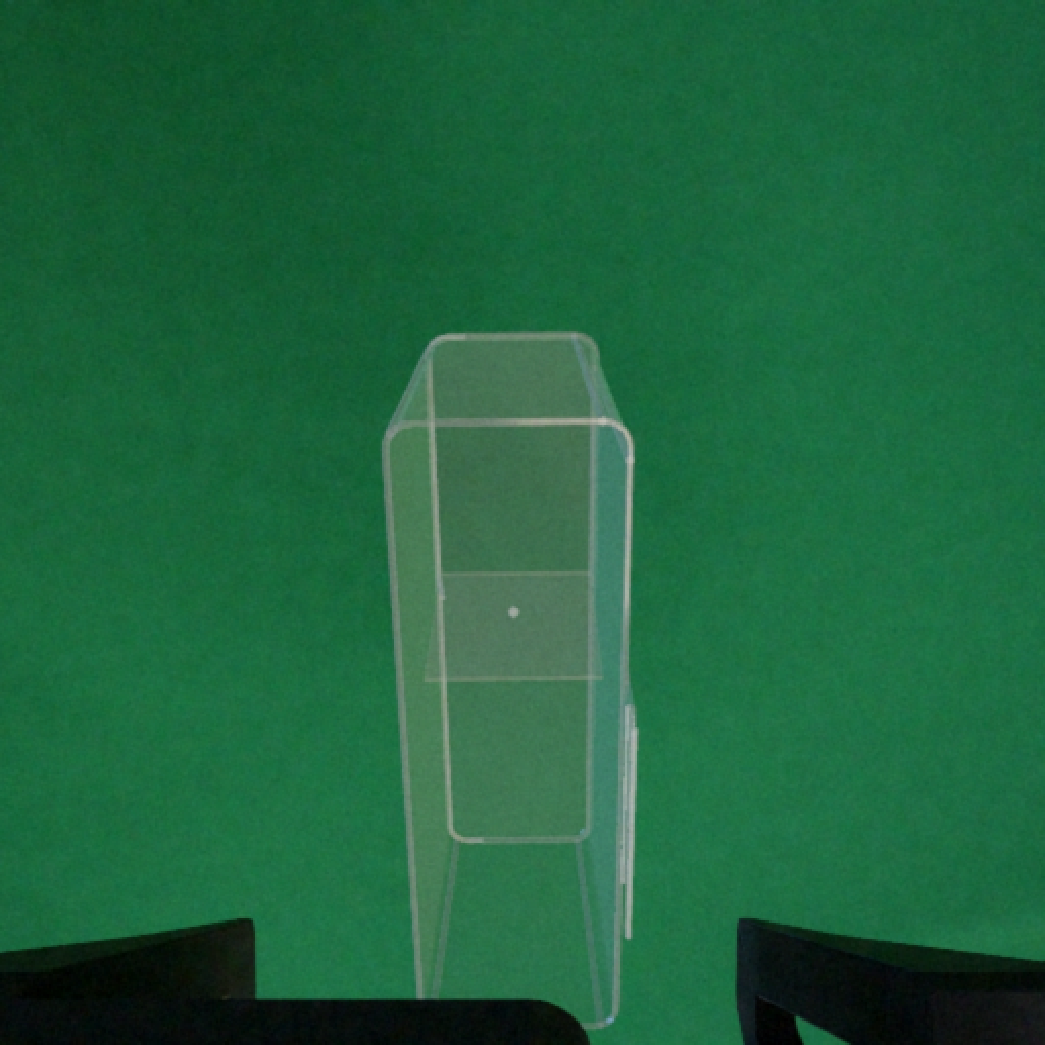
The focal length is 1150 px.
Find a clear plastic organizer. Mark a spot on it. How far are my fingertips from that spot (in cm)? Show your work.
Where the fingertips would meet: pixel (496, 960), depth ~ 18.1 cm
Clear plastic organizer: pixel (509, 645), depth ~ 25.4 cm
Ahead = object depth - fingertip depth = 25.4 - 18.1 = 7.3 cm
Right of the fingertips ~ 0.1 cm
Down from the fingertips ~ -4.2 cm
Distance = sqrt(ahead**2 + right**2 + down**2) = sqrt(7.3**2 + 0.1**2 + (-4.2)**2) = 8.4 cm
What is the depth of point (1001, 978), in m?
0.11
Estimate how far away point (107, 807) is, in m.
0.32
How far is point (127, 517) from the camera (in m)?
0.29
